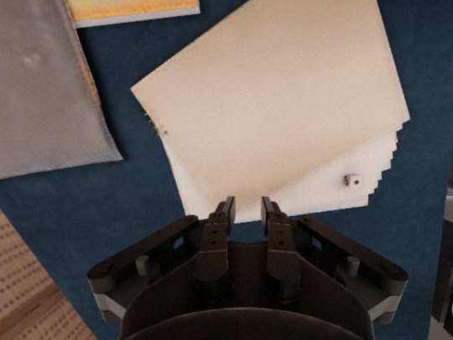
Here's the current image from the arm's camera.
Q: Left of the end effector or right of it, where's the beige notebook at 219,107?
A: Left
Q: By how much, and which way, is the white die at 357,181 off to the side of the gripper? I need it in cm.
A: Right: 15.0 centimetres
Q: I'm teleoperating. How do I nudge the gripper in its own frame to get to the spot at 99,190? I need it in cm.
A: Left: 23.4 centimetres, down: 1.6 centimetres, forward: 10.0 centimetres
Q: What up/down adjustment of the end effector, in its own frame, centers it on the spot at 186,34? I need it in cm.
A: Up: 18.0 centimetres
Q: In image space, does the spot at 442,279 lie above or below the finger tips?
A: Below
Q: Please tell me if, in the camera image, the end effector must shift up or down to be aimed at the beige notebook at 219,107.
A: Up
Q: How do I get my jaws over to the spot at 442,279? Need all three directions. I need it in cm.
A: Right: 37.1 centimetres, down: 19.4 centimetres, forward: 10.3 centimetres
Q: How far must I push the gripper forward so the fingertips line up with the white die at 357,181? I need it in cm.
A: 7.6 centimetres
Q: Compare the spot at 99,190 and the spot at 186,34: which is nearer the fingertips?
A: The spot at 186,34
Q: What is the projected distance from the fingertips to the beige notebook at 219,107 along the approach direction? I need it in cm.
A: 9.3 centimetres
